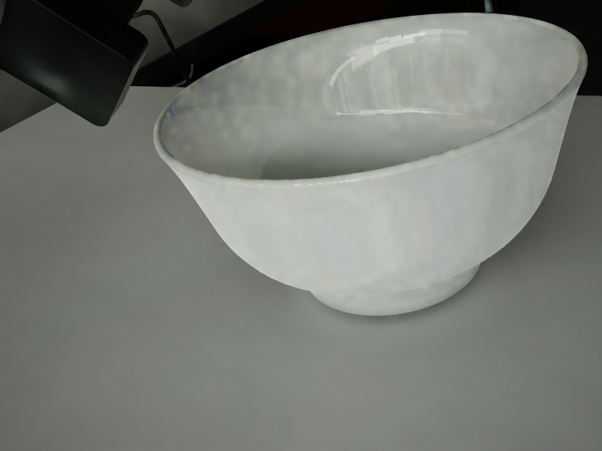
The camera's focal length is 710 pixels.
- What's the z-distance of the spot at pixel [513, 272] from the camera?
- about 8.7 inches
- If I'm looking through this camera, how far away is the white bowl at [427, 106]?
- about 10.2 inches
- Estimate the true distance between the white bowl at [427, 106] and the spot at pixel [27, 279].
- about 6.7 inches
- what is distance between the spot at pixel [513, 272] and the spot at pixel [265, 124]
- about 4.0 inches
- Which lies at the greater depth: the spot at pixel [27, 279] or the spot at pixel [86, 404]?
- the spot at pixel [27, 279]
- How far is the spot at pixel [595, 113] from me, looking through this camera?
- about 12.0 inches
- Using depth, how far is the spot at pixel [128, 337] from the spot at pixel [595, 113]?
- about 8.5 inches
